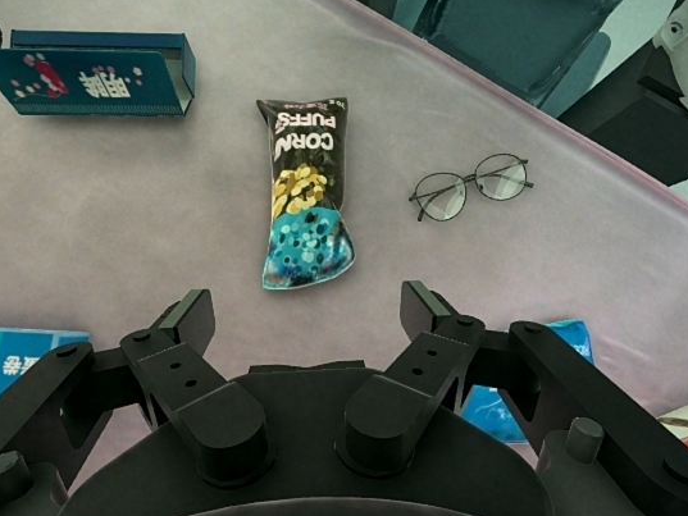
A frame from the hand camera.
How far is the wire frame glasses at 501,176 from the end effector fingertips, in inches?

Roughly 11.7 in

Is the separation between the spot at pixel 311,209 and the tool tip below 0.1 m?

No

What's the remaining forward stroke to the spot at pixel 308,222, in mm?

Roughly 162 mm

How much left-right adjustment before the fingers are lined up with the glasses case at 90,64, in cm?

Left by 18.3 cm

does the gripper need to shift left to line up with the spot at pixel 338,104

No

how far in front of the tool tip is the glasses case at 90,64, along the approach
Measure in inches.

Roughly 7.8 in

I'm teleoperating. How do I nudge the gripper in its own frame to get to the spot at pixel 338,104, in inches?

Right by 1.3 in, up by 4.4 in and forward by 8.8 in

